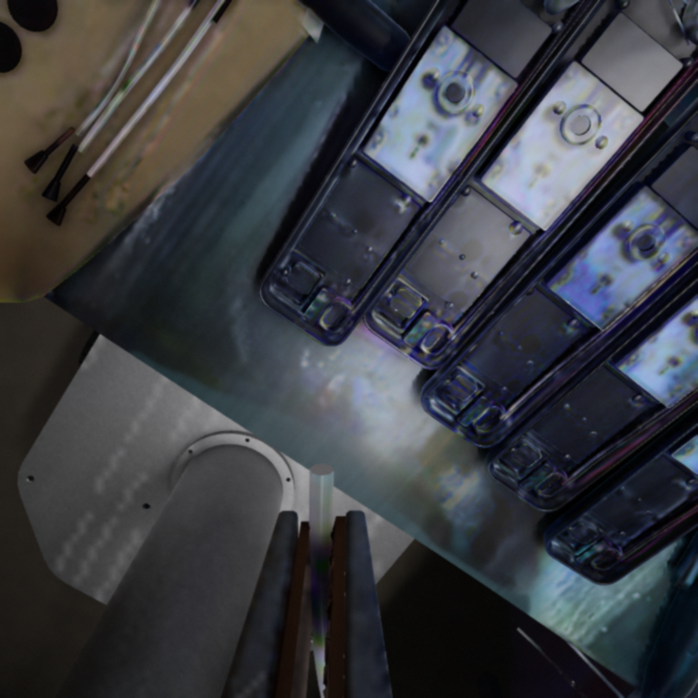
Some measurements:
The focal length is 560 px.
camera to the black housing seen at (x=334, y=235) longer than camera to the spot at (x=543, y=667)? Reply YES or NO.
NO
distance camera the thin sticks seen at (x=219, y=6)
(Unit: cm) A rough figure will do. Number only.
36
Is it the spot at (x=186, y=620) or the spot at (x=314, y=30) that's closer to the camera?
spot at (x=314, y=30)
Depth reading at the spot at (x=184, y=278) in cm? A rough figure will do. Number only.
42
